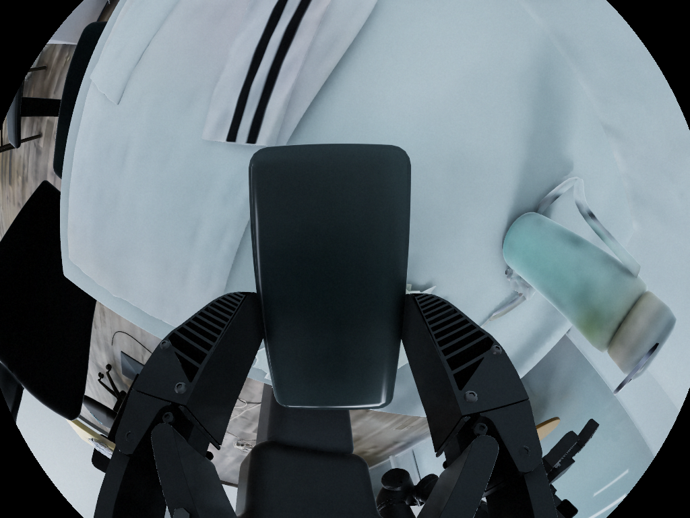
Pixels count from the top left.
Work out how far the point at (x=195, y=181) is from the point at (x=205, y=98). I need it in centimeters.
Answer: around 7.2cm
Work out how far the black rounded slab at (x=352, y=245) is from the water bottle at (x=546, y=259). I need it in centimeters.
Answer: around 21.9cm
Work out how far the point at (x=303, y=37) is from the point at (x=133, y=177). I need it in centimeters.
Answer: around 19.5cm
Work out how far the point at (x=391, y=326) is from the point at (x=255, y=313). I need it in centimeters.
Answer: around 5.9cm
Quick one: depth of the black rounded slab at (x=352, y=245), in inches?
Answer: around 3.8in
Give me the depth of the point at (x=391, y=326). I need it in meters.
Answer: around 0.106m
